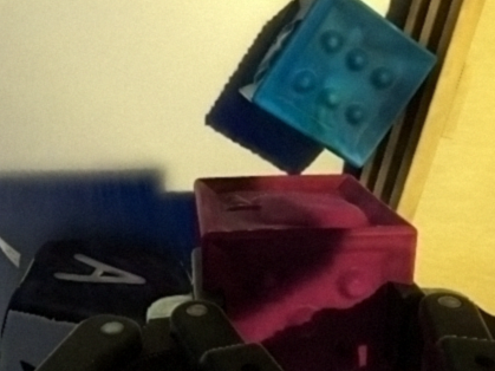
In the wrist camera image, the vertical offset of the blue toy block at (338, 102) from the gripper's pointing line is 4 cm up.
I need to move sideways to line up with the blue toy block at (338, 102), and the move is 3 cm right.
